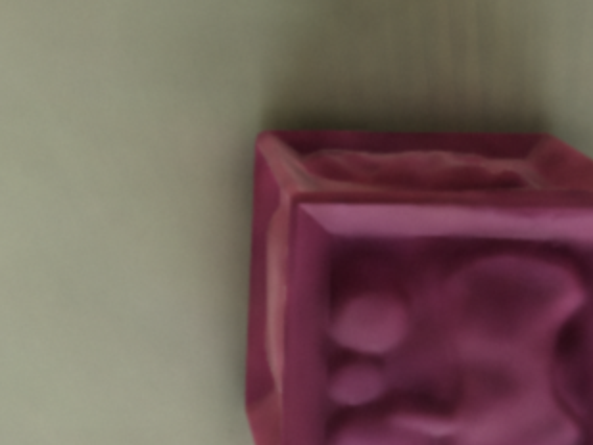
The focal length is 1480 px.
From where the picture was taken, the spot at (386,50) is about 26.4cm away.
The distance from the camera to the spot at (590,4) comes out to 26.6cm.
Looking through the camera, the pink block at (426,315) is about 22.2cm away.
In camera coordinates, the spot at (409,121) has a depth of 26.8cm.
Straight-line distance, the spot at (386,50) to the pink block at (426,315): 6.1cm.
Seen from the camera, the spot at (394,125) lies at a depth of 26.7cm.
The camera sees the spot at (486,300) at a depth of 21.9cm.
